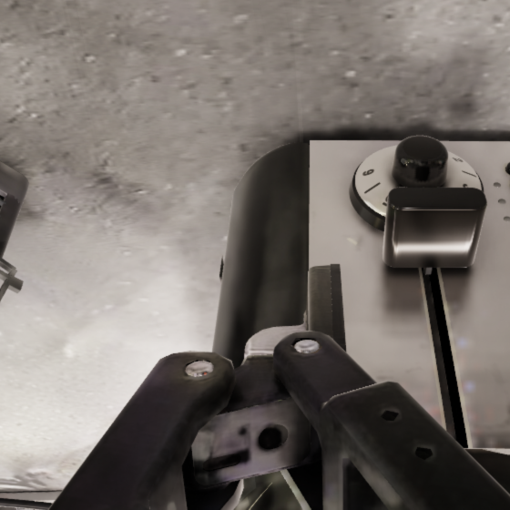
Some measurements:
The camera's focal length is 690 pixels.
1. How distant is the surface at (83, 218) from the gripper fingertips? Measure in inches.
About 8.7 in.
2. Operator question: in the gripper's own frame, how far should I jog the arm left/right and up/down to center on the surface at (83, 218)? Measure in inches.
Move 5.8 in to the left and 1.4 in down.
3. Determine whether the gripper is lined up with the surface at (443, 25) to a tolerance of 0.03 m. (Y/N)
N.
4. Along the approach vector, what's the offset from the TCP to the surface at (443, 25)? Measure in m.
That'd be 0.124 m.
